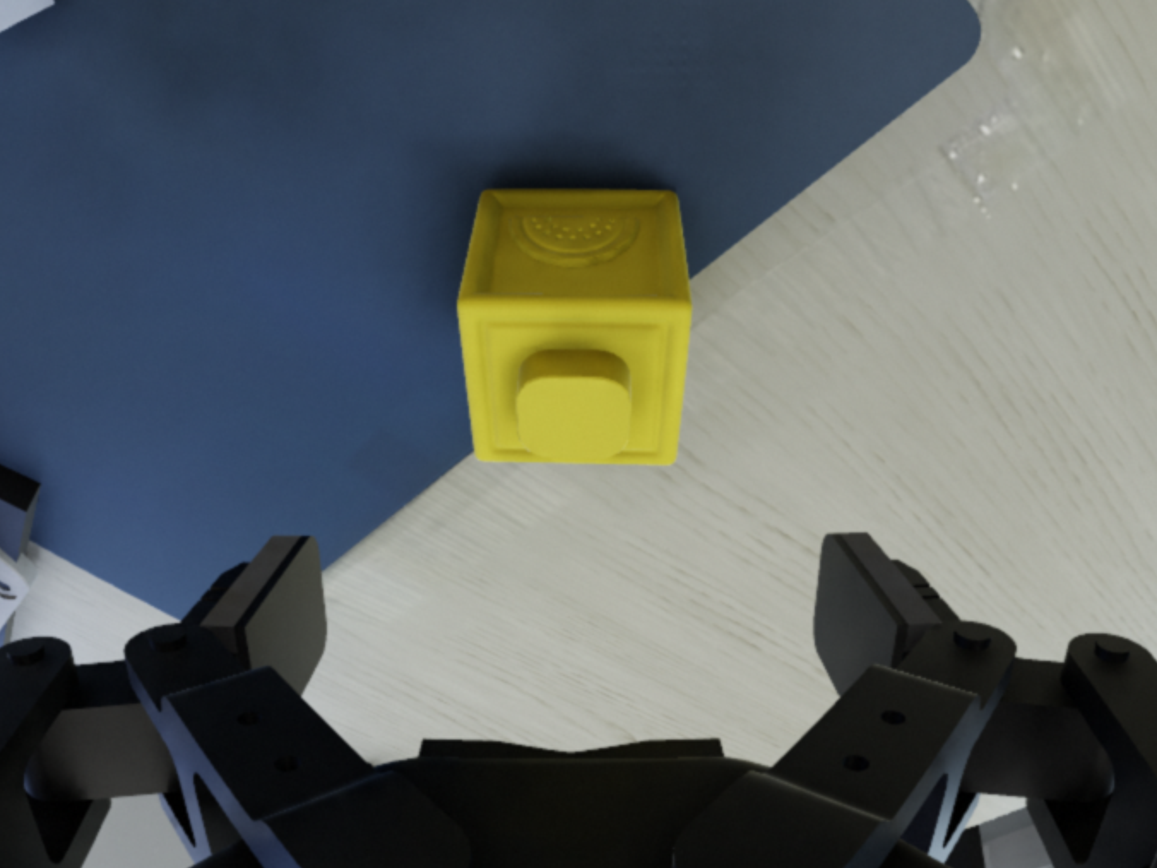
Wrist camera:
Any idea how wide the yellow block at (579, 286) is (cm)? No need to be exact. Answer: 5 cm.
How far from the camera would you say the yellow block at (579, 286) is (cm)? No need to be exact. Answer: 20 cm.
